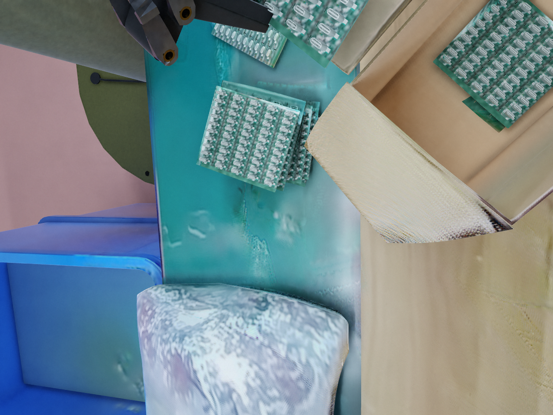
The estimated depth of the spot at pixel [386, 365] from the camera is 0.427 m.
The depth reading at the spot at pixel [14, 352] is 0.976 m.
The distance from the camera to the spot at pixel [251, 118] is 0.383 m.
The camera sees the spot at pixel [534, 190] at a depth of 0.229 m.
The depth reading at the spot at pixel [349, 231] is 0.442 m.
